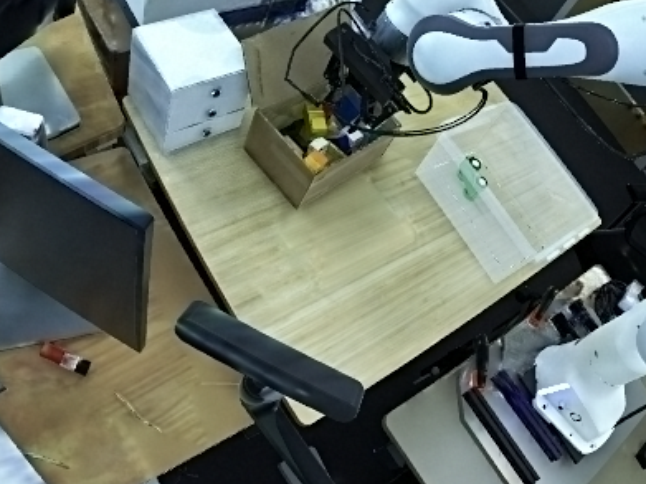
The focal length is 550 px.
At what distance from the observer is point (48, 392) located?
78.9cm

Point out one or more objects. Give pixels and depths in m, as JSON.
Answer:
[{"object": "clear plastic bin", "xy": [534, 228], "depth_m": 1.154}]

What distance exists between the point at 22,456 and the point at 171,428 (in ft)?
0.80

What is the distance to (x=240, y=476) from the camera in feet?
4.88

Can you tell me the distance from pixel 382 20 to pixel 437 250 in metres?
0.47

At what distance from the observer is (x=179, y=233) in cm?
179.2

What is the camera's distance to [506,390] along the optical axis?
0.92 meters

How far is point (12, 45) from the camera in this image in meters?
0.95

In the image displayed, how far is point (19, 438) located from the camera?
73.9 centimetres

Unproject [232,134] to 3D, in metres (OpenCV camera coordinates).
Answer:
(-0.173, -0.202, 1.022)

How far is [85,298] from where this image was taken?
63.8 centimetres

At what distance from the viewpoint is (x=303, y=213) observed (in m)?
0.99

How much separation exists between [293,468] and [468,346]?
1.829ft

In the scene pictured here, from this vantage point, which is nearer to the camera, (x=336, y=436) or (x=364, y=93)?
(x=364, y=93)

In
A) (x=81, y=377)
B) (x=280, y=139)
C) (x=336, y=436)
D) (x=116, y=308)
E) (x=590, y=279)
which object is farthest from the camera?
(x=336, y=436)

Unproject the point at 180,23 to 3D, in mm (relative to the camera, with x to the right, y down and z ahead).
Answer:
(-253, -378, 893)

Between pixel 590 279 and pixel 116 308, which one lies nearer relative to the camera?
pixel 116 308

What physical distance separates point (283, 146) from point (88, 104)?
433 millimetres
